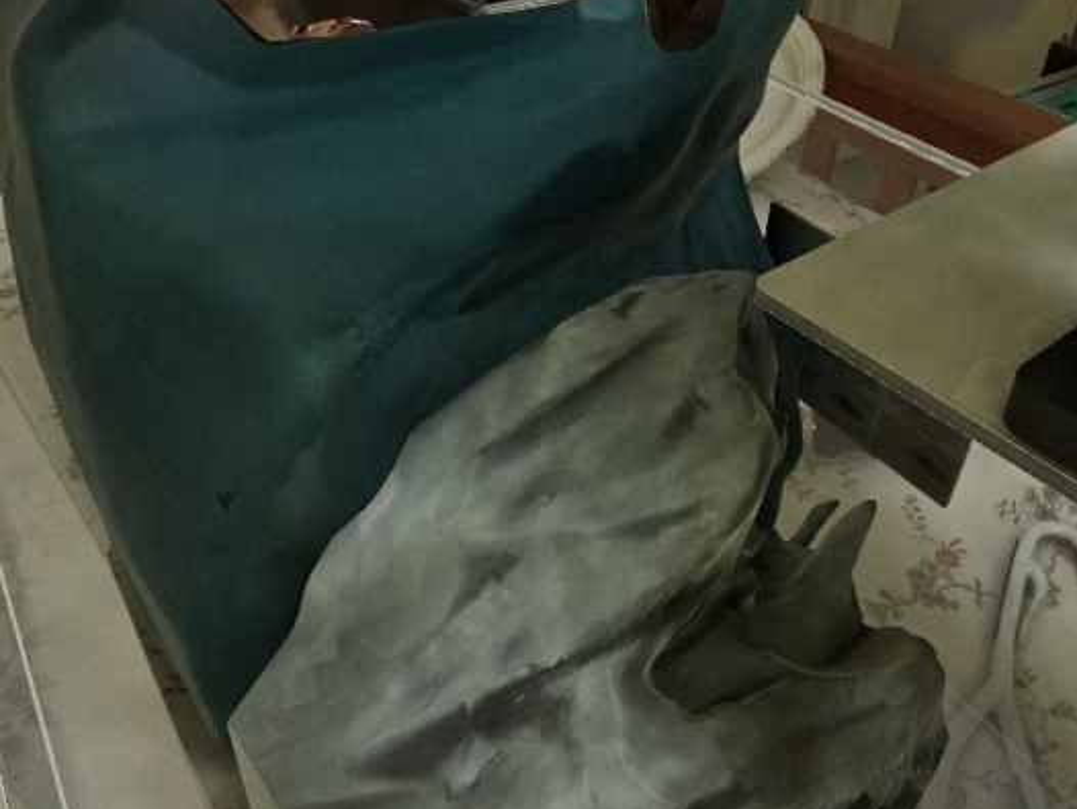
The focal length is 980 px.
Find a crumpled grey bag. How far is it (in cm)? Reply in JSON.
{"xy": [631, 754], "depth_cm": 29.8}
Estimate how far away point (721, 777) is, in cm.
29.9
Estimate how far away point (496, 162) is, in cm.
31.3
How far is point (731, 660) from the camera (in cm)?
36.3
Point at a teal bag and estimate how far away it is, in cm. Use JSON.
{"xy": [369, 207], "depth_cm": 30.5}
